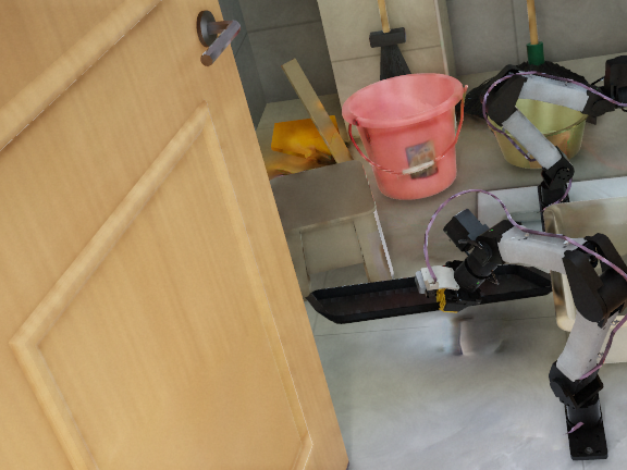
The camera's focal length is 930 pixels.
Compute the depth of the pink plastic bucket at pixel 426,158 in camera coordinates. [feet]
8.6 feet
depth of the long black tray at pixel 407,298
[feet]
6.8 feet
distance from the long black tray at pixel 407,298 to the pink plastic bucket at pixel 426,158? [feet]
2.2 feet
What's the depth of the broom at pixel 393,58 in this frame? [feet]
9.4 feet
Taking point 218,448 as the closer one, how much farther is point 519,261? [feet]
1.2 feet
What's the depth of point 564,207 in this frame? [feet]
7.3 feet
